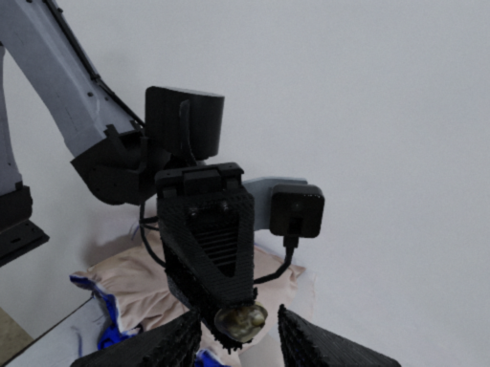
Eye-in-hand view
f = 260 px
lateral/vertical alignment correction for point (x=114, y=156) 0.126m left; 0.088m up
left or right to line up w/ point (x=159, y=102)? left
depth from camera for point (x=290, y=293) approx. 0.498m
Align with point (x=290, y=293): left or right? right
How far is point (x=159, y=102) in front of your fingers, counting only the gripper's forward direction? approx. 0.119m
how far is point (x=159, y=102) off the gripper line vertically in the hand cam 0.138m up
